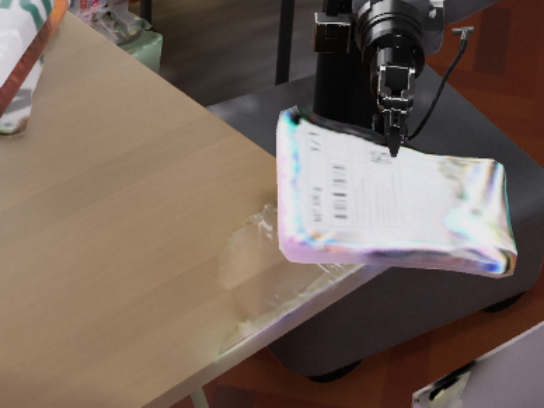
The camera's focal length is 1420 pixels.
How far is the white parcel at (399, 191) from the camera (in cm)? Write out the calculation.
Physical span ≈ 23.0 cm
Opposite edges: (277, 182), (507, 199)
Span in the image = √((507 - 277)² + (199 - 182)²) = 231 px
Depth = focal length · physical span / span in the image = 1420 · 23.0 / 231 = 141.4 cm
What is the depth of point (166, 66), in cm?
283.5
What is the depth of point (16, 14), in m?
1.594
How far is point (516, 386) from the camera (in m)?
1.806
